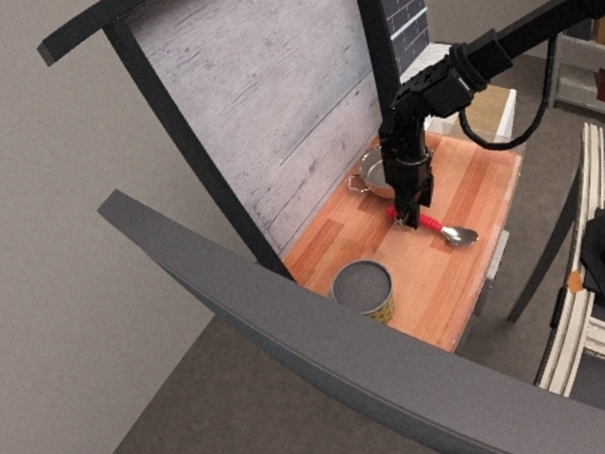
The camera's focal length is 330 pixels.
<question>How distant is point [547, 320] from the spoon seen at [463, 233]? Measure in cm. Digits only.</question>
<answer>102.6</answer>
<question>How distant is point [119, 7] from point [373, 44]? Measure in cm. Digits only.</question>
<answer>41.0</answer>
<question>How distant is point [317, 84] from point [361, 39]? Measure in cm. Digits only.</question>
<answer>13.5</answer>
